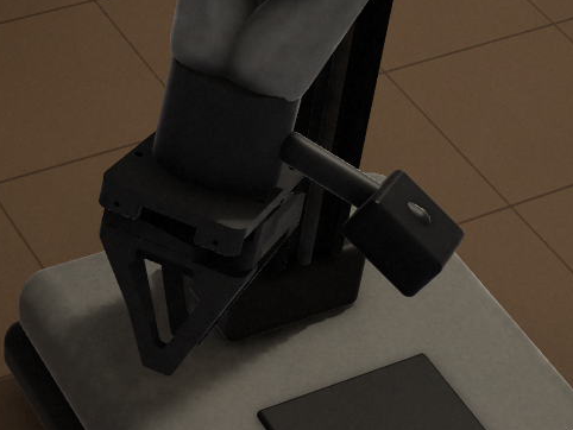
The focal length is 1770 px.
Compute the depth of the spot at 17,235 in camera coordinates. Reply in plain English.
The camera is 2.2 m from the spot at 17,235.
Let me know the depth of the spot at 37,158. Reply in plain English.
Maybe 2.3 m.
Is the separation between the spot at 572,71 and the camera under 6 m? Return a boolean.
True
